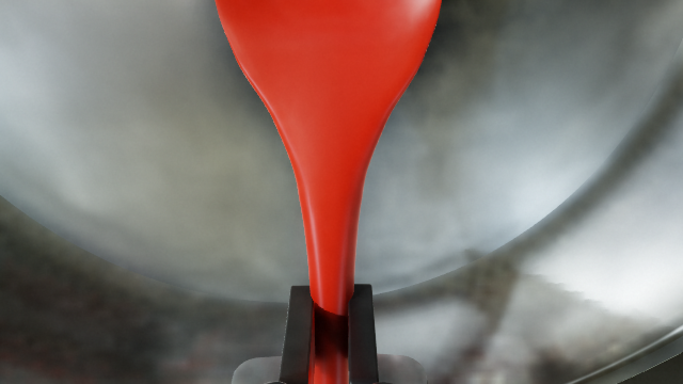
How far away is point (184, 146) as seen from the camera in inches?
6.31

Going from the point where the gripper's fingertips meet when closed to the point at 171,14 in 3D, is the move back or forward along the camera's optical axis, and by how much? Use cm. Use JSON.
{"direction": "back", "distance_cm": 2.0}

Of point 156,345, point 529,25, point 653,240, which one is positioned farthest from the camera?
point 156,345

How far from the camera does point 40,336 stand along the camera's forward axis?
186mm

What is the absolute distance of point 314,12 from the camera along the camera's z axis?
0.371 ft

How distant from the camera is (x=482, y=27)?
0.451ft

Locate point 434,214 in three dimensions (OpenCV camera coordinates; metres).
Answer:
(0.034, 0.008, 0.181)

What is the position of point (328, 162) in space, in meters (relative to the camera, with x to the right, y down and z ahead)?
(-0.003, -0.007, 0.123)

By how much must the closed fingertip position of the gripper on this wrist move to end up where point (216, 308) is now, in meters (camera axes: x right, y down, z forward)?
(-0.051, 0.014, 0.057)

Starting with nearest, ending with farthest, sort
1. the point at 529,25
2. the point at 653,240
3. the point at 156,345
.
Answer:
the point at 529,25, the point at 653,240, the point at 156,345

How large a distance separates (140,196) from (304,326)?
8.1cm

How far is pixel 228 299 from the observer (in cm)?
20.9

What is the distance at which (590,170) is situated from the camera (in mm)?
170

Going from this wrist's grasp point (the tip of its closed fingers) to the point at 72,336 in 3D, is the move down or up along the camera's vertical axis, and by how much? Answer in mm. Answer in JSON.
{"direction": "down", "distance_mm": 20}

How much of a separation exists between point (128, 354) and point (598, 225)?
18.7 centimetres

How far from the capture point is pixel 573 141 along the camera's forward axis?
0.162 metres

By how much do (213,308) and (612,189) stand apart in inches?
6.34

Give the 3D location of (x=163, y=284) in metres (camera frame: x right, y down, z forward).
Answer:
(-0.073, 0.038, 0.202)

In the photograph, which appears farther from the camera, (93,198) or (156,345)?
(156,345)

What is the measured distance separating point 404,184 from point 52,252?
135 mm

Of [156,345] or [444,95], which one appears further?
[156,345]

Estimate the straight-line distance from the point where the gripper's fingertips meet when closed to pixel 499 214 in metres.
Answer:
0.072

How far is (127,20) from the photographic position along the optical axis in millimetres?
134

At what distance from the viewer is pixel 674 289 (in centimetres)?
16.2

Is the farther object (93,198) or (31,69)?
(93,198)

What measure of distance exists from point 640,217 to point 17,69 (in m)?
0.202

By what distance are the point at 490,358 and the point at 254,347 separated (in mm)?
98
